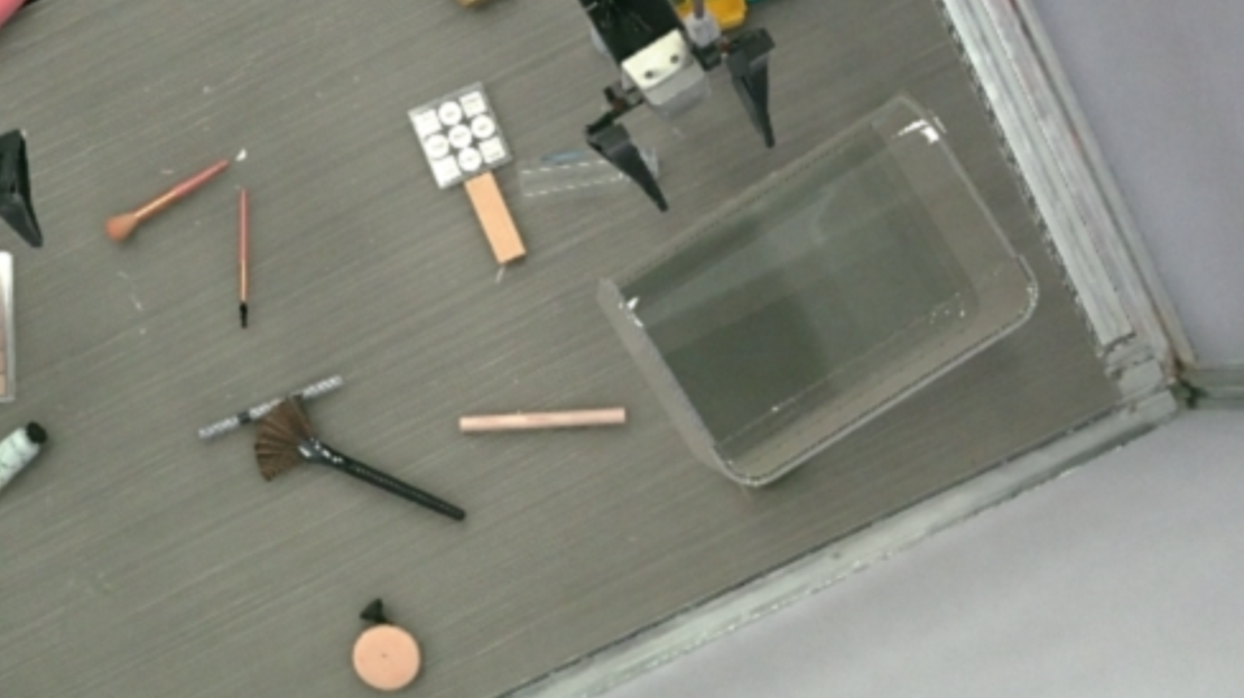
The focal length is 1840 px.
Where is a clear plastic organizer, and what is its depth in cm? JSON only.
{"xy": [865, 278], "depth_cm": 123.5}
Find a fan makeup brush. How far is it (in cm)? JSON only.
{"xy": [281, 441], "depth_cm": 154.9}
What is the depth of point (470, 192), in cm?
153.9
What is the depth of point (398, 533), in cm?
156.2
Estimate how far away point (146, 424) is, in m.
1.560
